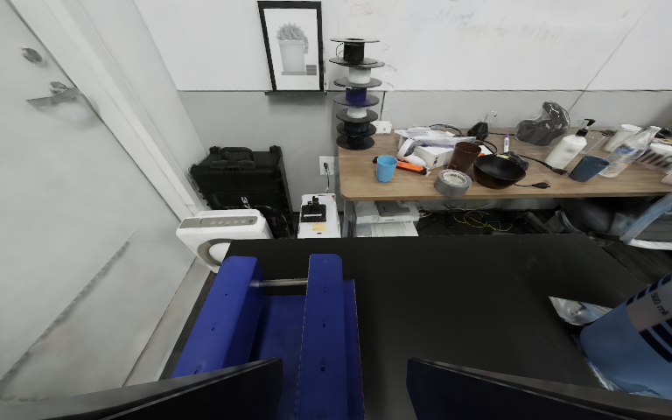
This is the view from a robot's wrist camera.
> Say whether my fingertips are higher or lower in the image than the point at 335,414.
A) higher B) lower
A) higher
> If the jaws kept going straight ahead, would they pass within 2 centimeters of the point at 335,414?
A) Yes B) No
B) No
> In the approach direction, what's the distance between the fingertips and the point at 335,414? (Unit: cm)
1.7 centimeters
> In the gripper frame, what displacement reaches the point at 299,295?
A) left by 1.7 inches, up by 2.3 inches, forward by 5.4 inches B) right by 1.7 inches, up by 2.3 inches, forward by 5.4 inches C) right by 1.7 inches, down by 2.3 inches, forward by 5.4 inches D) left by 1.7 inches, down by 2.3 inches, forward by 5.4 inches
D) left by 1.7 inches, down by 2.3 inches, forward by 5.4 inches
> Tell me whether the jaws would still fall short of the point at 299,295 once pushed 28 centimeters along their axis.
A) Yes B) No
B) No
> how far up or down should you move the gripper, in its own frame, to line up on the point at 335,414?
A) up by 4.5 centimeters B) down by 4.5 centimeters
B) down by 4.5 centimeters
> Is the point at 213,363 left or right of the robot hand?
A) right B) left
B) left
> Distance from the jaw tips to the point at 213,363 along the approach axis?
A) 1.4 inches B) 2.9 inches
A) 1.4 inches
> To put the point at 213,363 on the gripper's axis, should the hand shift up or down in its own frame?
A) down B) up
A) down
